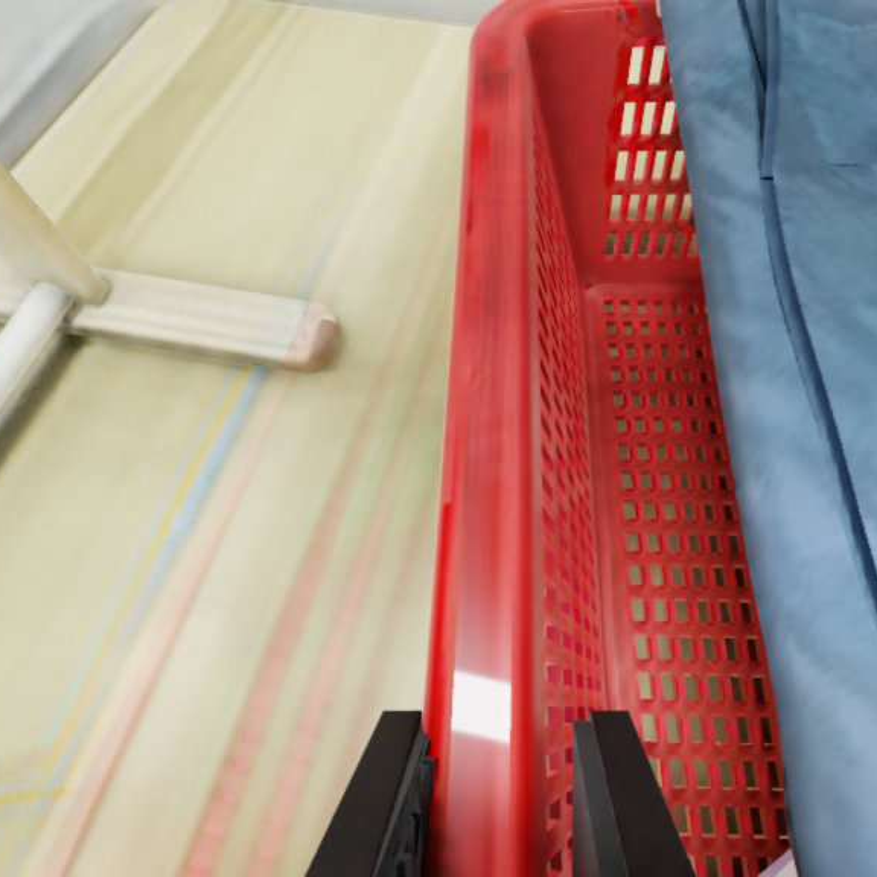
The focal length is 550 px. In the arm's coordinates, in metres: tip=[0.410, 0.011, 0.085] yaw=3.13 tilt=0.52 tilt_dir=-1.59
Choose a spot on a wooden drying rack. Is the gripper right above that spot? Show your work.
Wooden drying rack: at (86, 297)
Where the gripper would land: (509, 752)
Error right in the picture ≈ -0.176 m
Error up in the picture ≈ 0.165 m
Picture right, in the arm's axes = (cos(yaw), sin(yaw)) = (cos(3.13), sin(3.13)) = (-1.000, 0.012)
Picture up, in the arm's axes = (-sin(yaw), cos(yaw)) = (-0.012, -1.000)
Move = error right × picture right + error up × picture up = -0.176 × (-1.000, 0.012) + 0.165 × (-0.012, -1.000) = (0.174, -0.167) m
Goal = tip + move = (0.410, 0.011) + (0.174, -0.167) = (0.584, -0.156) m
Length of the move = √(0.174² + (-0.167)²) = 0.241 m
Lined up (within 0.02 m)? 0.241 ≥ 0.02, so no
